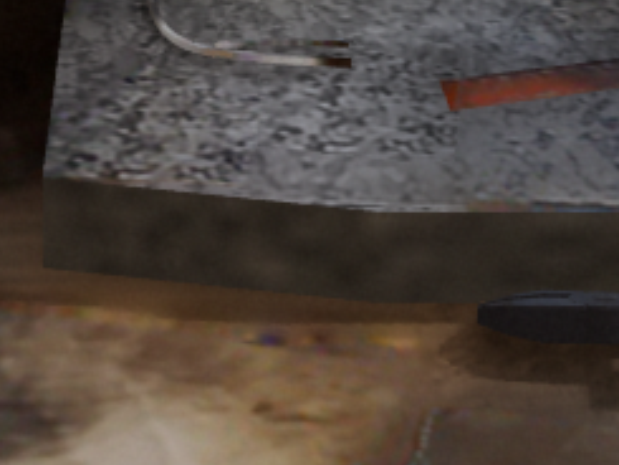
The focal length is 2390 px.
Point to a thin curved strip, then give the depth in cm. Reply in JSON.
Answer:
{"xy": [226, 46], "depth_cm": 67.1}

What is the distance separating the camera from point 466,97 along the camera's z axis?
0.662 metres

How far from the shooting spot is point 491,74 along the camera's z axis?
0.671 meters

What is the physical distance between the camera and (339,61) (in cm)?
66.7

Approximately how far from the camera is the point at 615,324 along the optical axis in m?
0.616
